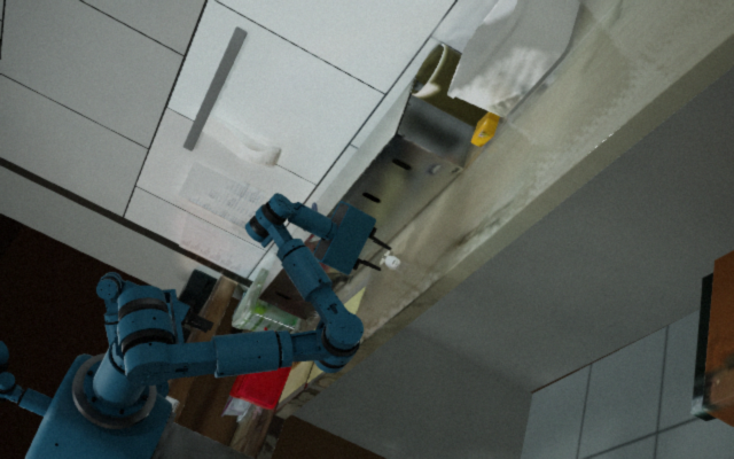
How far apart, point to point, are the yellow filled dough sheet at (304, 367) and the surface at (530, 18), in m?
1.21

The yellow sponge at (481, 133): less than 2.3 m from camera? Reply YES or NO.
YES.

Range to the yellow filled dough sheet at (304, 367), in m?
2.37

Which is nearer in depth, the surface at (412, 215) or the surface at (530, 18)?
surface at (530, 18)

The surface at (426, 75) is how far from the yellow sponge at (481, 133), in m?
0.23

